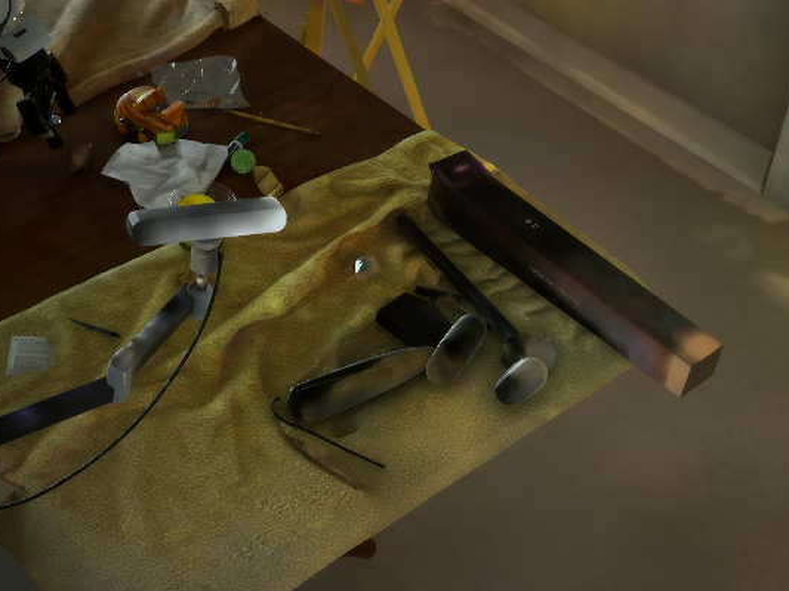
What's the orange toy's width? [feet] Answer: 0.4
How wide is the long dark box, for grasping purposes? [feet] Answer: 0.3
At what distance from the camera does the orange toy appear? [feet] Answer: 9.1
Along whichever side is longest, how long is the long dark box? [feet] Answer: 1.8
